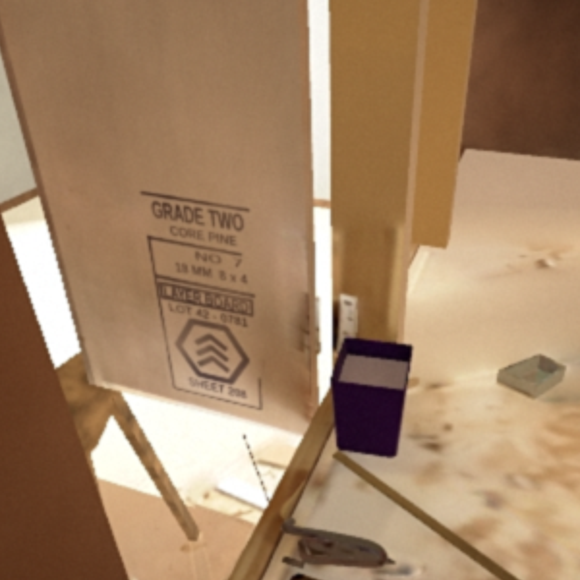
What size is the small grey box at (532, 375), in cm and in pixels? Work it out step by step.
True size ≈ 5.9 cm
Edge pixels: (508, 365), (554, 384)
Size in pixels = √((554 - 508)² + (384 - 365)²) = 50 px
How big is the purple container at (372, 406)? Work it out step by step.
True size ≈ 11.7 cm
Edge pixels: (359, 452), (375, 340)
Size in pixels = √((375 - 359)² + (452 - 340)²) = 113 px
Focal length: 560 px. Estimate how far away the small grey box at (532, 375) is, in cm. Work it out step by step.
Depth = focal length · true size / size in pixels = 560 · 5.9 / 50 = 66.1 cm
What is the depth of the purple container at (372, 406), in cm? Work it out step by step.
Depth = focal length · true size / size in pixels = 560 · 11.7 / 113 = 58.0 cm
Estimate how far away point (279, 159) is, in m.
0.555
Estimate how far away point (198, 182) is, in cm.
59.7
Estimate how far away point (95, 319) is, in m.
0.762
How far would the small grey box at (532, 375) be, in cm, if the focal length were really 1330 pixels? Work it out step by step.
Depth = focal length · true size / size in pixels = 1330 · 5.9 / 50 = 156.9 cm
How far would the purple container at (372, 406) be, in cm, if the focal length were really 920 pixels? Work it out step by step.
Depth = focal length · true size / size in pixels = 920 · 11.7 / 113 = 95.3 cm
